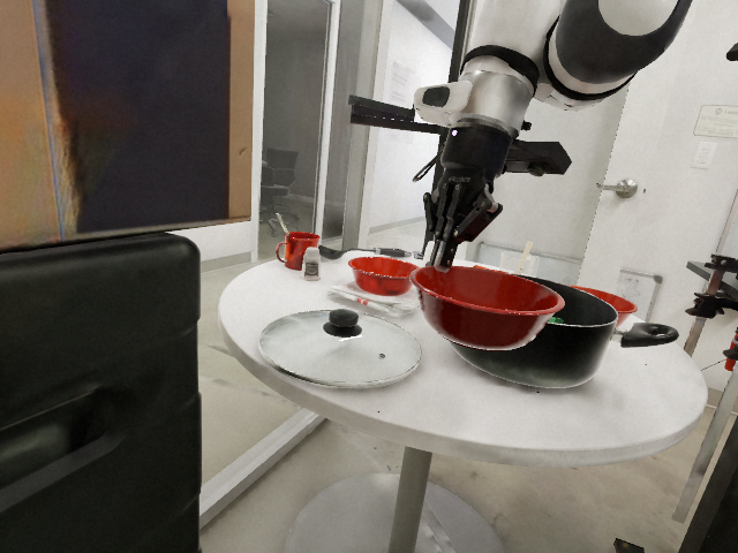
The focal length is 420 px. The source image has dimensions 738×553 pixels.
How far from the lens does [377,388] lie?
547mm

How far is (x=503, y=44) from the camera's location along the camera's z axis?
1.502 ft

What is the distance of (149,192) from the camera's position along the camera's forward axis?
0.359m

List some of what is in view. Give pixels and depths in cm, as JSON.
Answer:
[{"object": "grey shaker", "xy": [313, 274], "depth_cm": 94.4}, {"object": "red mug", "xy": [300, 245], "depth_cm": 99.4}, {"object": "red bowl", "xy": [472, 294], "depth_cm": 52.8}, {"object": "glass pot lid", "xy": [381, 349], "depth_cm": 60.2}, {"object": "black serving spoon", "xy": [329, 256], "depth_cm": 111.6}]

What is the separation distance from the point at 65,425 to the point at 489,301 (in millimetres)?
440

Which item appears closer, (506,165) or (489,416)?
(489,416)

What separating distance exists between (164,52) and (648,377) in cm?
77.3

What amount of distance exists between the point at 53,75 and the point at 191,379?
0.911ft

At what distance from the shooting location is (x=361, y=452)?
1.494m

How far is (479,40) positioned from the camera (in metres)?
0.475

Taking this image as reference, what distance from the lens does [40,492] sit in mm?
306

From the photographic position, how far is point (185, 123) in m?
0.374

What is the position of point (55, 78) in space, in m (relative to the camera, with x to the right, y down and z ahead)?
(-0.210, -0.133, 0.282)

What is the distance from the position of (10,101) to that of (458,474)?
151.4 centimetres

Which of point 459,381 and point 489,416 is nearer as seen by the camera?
point 489,416

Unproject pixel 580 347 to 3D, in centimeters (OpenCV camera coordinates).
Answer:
(28.1, 9.4, 55.8)

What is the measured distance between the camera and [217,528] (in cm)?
114.4

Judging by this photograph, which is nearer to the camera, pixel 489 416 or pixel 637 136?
pixel 489 416
